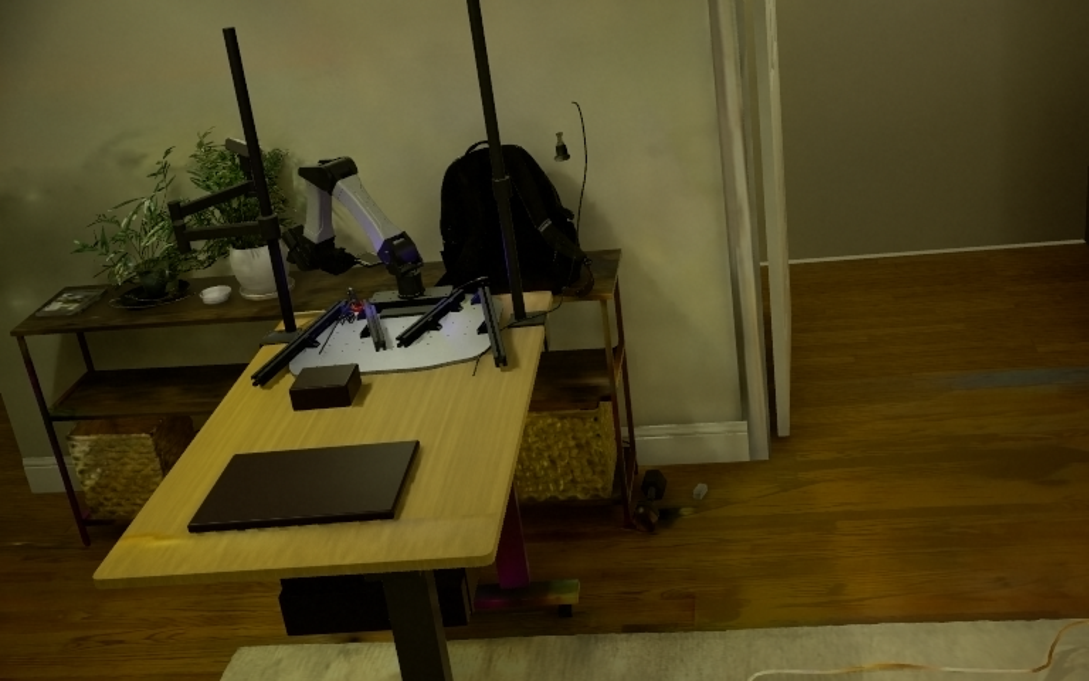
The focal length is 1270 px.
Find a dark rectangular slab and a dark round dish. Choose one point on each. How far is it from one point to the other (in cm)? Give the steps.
Dark rectangular slab: at (292, 478), depth ≈ 232.7 cm
Dark round dish: at (129, 301), depth ≈ 387.0 cm
Gap in the image plane ≈ 88.5 cm
Depth gap = 387.0 - 232.7 = 154.3 cm
Total distance = √(gap in the image plane² + depth gap²) = √(88.5² + 154.3²) = 177.9 cm
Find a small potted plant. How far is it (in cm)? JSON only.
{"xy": [153, 267], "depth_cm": 386.3}
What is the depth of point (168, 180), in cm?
390.1
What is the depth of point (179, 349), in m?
4.144
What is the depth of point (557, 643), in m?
3.299
